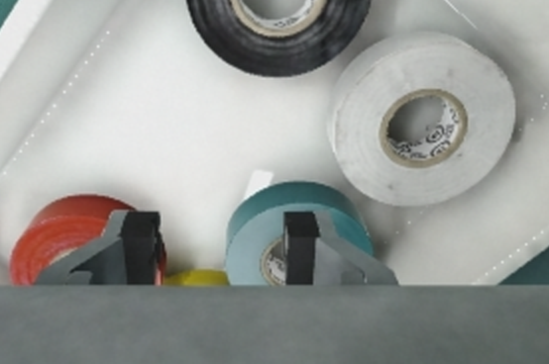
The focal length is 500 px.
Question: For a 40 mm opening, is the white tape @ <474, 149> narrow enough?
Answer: No.

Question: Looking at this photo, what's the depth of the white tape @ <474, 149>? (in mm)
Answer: 217 mm.

